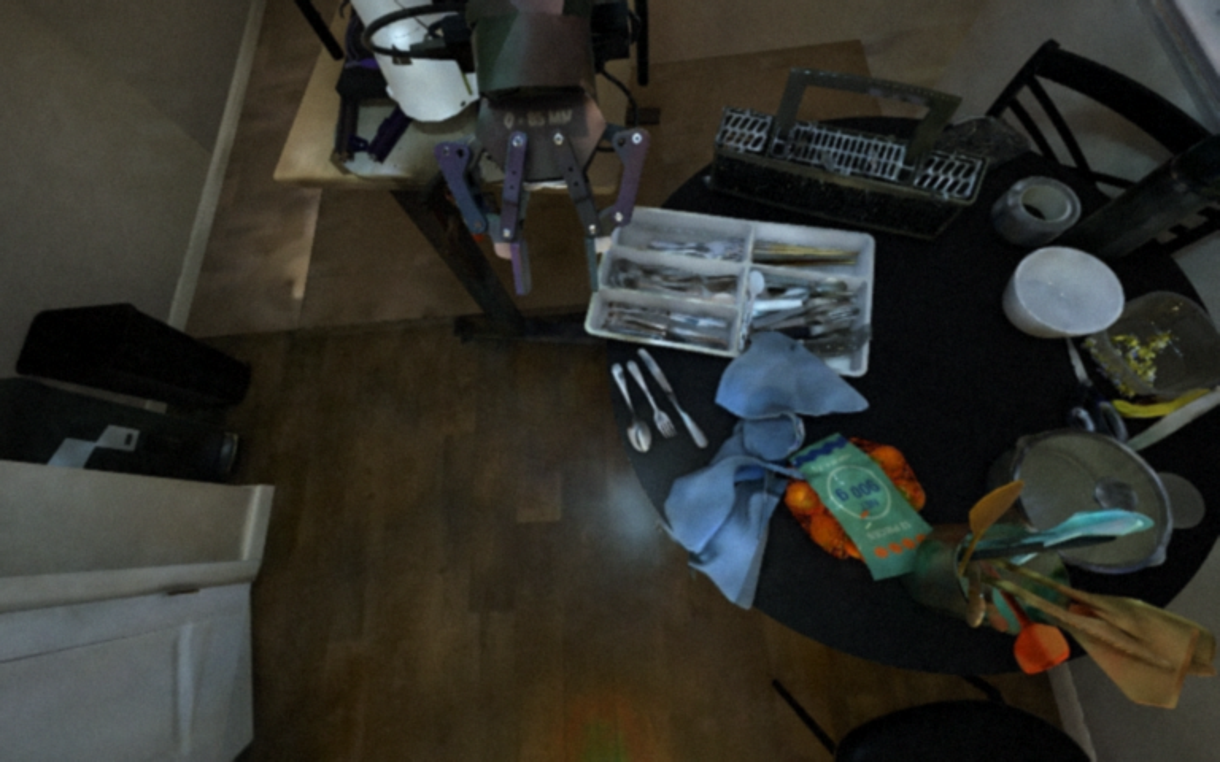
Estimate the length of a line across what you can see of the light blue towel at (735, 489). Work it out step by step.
True size ≈ 42.0 cm
Edge pixels: (689, 570), (815, 355)
Apparent size = sqrt((815 - 689)^2 + (570 - 355)^2) = 249 px
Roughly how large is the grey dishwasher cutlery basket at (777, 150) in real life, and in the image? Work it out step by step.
True size ≈ 45.6 cm
Edge pixels: (721, 117), (982, 177)
Apparent size = sqrt((982 - 721)^2 + (177 - 117)^2) = 268 px
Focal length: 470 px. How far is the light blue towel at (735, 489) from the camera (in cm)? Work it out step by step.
Distance from the camera = focal length * true size / apparent size = 470 * 42.0 / 249 = 79.3 cm
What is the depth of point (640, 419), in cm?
84.3
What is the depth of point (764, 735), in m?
1.299
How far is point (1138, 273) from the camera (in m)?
0.858
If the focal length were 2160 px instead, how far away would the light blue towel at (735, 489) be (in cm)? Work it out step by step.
Distance from the camera = focal length * true size / apparent size = 2160 * 42.0 / 249 = 364.3 cm
